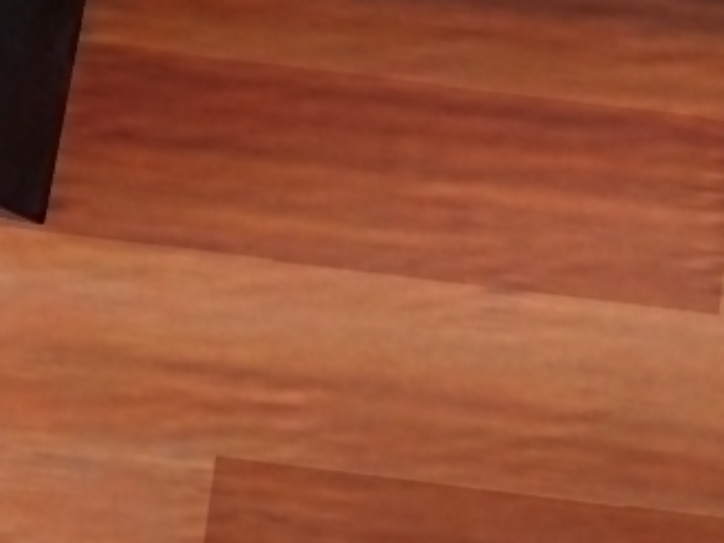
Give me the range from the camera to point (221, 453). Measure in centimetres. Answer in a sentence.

In this image, the depth of point (221, 453) is roughly 22.2 cm.

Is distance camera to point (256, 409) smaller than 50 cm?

Yes.

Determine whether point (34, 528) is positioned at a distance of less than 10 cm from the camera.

No.

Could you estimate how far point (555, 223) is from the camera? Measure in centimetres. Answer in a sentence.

Point (555, 223) lies at roughly 21.9 cm from the camera.

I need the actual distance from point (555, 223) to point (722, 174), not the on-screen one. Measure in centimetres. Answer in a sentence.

A string stretched from point (555, 223) to point (722, 174) would measure 2.7 cm.

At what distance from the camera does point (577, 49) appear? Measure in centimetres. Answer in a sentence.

Measured from the camera, point (577, 49) is 22.2 cm away.

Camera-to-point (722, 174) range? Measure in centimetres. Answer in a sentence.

The distance from the camera to point (722, 174) is 21.7 cm.

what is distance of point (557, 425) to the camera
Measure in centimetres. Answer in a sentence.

The depth of point (557, 425) is 21.5 cm.

